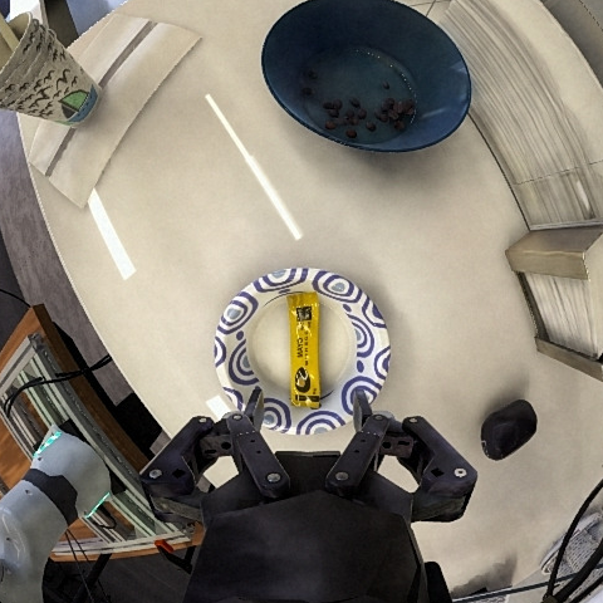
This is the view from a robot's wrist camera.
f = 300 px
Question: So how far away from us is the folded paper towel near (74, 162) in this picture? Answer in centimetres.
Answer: 24.2

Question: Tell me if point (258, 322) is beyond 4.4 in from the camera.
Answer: yes

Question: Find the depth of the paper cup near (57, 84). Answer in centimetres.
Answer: 15.5

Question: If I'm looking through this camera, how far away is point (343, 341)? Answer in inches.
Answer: 10.9

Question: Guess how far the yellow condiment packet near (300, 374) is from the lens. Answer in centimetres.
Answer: 26.2

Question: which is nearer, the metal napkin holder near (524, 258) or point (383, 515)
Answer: point (383, 515)

